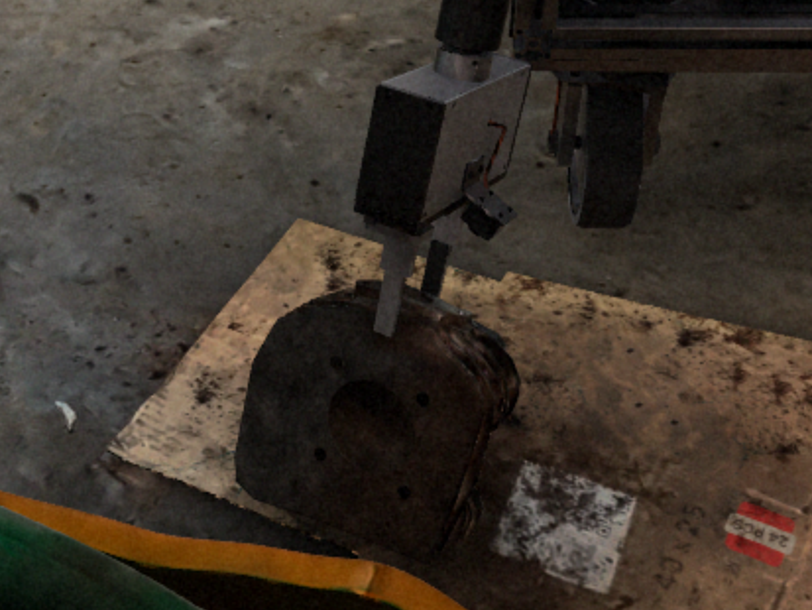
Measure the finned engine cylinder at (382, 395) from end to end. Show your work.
Physical size ≈ 17.7 cm
Edge pixels: (333, 527), (422, 291)
Size in pixels = √((422 - 333)² + (527 - 291)²) = 252 px
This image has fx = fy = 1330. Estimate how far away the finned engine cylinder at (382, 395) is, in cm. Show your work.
Distance = focal length × physical size / size in pixels = 1330 × 17.7 / 252 = 93.4 cm
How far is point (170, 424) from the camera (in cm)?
106.9
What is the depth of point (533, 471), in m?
1.018
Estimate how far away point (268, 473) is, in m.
0.957
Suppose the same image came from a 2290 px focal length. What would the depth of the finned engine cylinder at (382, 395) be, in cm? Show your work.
Distance = focal length × physical size / size in pixels = 2290 × 17.7 / 252 = 160.8 cm
